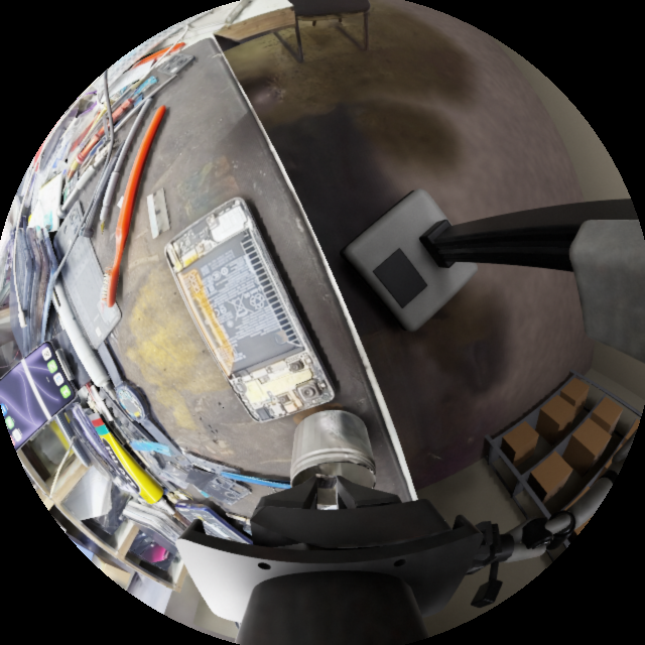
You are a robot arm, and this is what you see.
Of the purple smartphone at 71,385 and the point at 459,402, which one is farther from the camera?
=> point at 459,402
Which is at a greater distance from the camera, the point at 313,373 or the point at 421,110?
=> point at 421,110
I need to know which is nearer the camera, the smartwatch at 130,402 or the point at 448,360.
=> smartwatch at 130,402
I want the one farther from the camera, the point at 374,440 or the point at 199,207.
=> point at 374,440
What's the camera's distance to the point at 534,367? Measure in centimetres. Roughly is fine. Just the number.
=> 121
